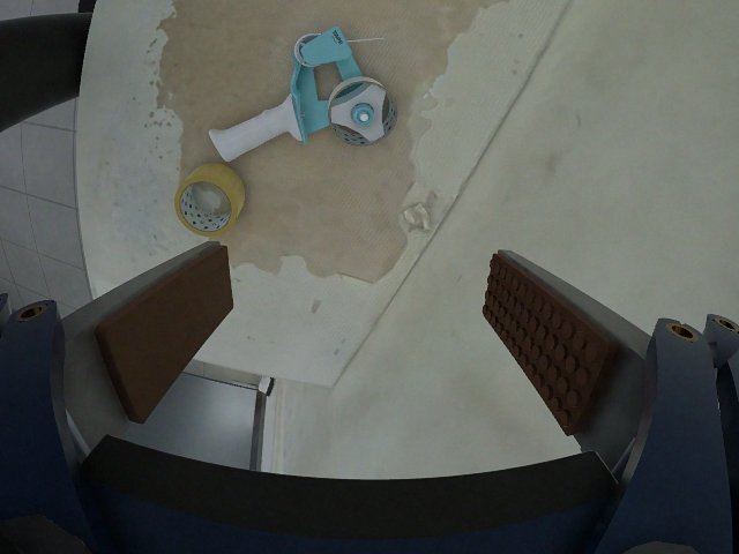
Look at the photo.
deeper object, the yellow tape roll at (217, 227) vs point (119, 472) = The yellow tape roll at (217, 227)
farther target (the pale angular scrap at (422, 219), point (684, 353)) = The pale angular scrap at (422, 219)
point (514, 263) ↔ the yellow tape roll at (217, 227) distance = 43 cm
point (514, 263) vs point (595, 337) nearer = Point (595, 337)
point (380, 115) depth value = 34 cm
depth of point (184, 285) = 6 cm
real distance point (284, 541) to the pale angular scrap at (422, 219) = 49 cm
